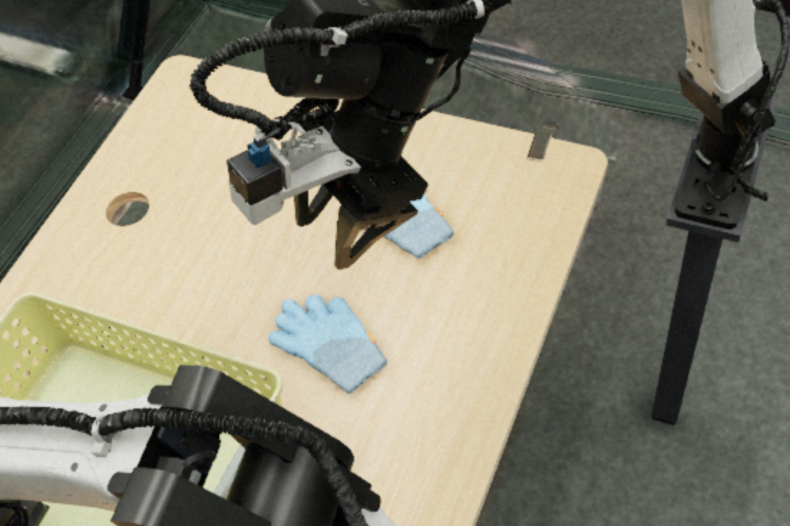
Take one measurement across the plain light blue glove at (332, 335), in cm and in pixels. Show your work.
Real size ≈ 7.8 cm
Edge pixels: (312, 368), (350, 308)
Size in pixels = √((350 − 312)² + (368 − 308)²) = 71 px
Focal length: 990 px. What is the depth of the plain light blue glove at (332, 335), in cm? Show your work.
Depth = focal length × real size / size in pixels = 990 × 7.8 / 71 = 108.8 cm
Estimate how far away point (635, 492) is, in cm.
157.8
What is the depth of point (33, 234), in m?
1.934
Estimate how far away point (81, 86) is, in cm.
216.3
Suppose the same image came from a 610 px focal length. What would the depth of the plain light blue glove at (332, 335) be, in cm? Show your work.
Depth = focal length × real size / size in pixels = 610 × 7.8 / 71 = 67.0 cm
